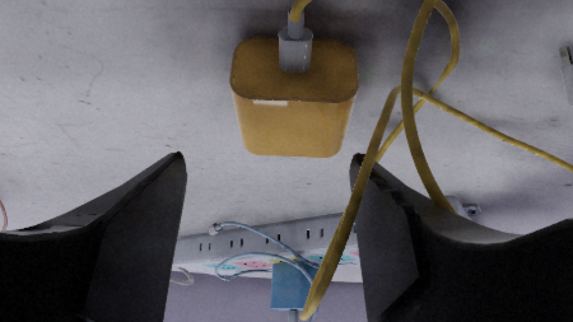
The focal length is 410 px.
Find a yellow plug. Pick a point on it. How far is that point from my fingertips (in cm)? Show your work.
Where the fingertips would meet: at (267, 146), depth ≈ 14.2 cm
Yellow plug: at (315, 107), depth ≈ 12.9 cm
Forward = object depth - fingertip depth = 12.9 - 14.2 = -1.3 cm
Right of the fingertips ≈ 1.6 cm
Down from the fingertips ≈ -1.1 cm
Total distance = sqrt(forward^2 + right^2 + down^2) = sqrt((-1.3)^2 + 1.6^2 + (-1.1)^2) = 2.3 cm
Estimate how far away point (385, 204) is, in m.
0.10
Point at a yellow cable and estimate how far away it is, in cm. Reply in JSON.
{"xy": [334, 251], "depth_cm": 11.2}
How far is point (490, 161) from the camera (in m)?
0.22
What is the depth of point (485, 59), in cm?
13.6
